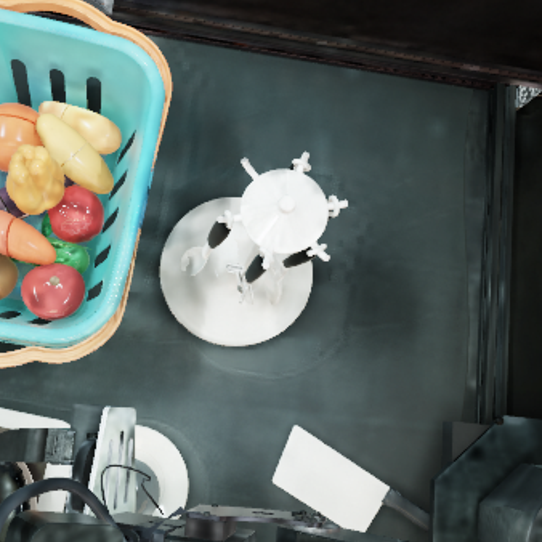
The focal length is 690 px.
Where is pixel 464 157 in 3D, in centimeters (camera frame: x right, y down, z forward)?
(18.8, -11.1, 70.8)

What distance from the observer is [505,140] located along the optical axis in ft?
2.31

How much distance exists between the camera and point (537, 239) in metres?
0.71

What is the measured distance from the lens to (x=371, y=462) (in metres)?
0.63

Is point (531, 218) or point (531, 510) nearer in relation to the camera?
point (531, 510)

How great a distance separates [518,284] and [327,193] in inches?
8.04

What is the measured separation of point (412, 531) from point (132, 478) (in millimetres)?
314

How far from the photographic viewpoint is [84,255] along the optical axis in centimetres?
58.0

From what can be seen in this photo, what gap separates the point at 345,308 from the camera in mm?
652

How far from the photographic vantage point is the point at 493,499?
1.952 feet

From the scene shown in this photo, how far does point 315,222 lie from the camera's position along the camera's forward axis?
1.475 feet

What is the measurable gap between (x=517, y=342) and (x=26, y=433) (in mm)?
476

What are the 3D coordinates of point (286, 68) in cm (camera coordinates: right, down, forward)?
(1.3, -19.8, 68.7)

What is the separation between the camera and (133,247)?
0.49m

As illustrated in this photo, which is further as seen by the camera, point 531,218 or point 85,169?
point 531,218

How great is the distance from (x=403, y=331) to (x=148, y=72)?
328 millimetres

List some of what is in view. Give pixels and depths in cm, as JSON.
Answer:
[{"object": "cleaver", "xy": [299, 472], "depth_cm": 60.9}]

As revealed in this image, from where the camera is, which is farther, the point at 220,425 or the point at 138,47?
the point at 220,425
